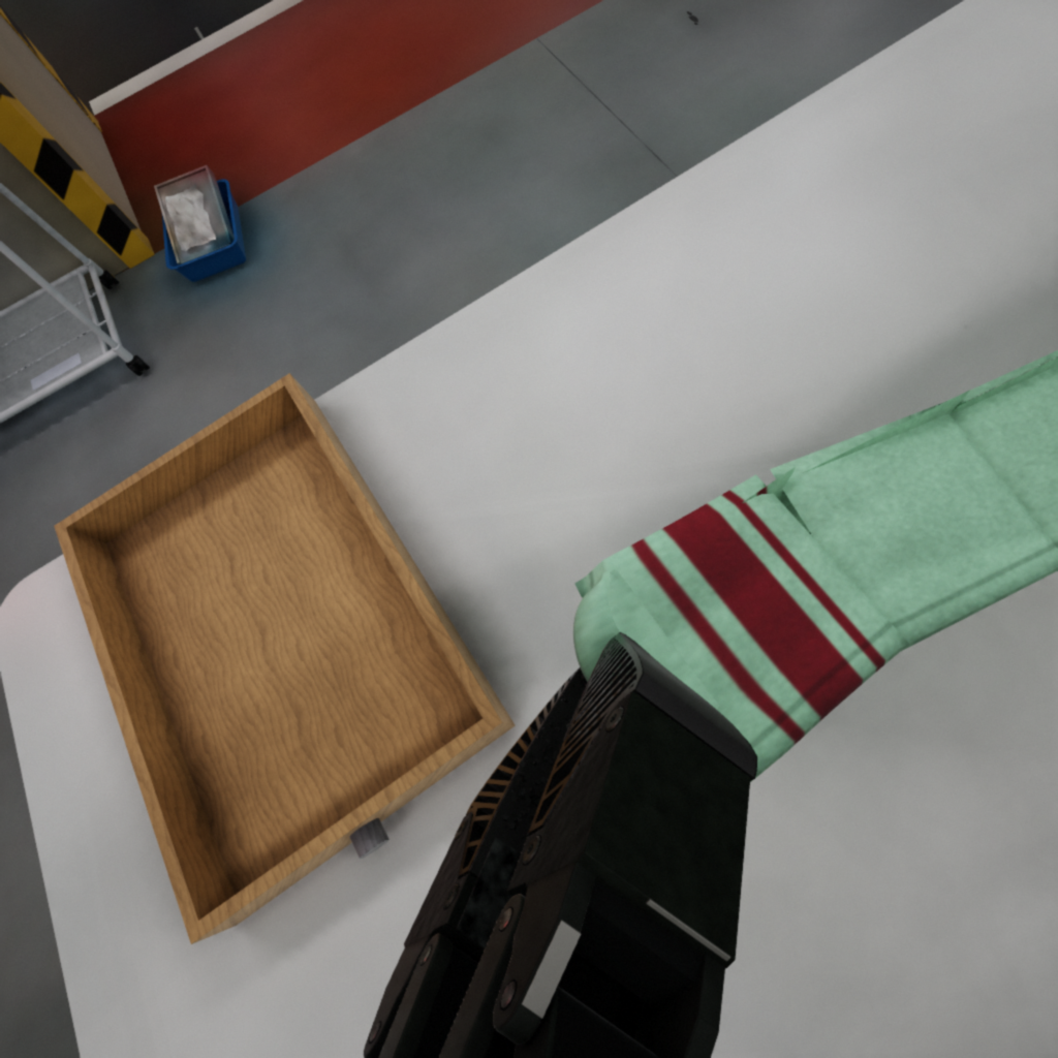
Prompt: Wider than 37 centimetres? I mean the container at (194, 238).
Response: no

Prompt: With the gripper opened to 42 centimetres, will the wooden container at (236, 533) fit between the fingers?
Response: yes

Prompt: Need to know how long the container at (194, 238) is before moving on. Write numbers in words.
Response: thirty-one centimetres

Prompt: Which of these two is further from the camera: the container at (194, 238), the wooden container at (236, 533)?
Response: the container

Prompt: depth of the rack at (61, 348)
Write numbers in words.
Response: one hundred sixty centimetres

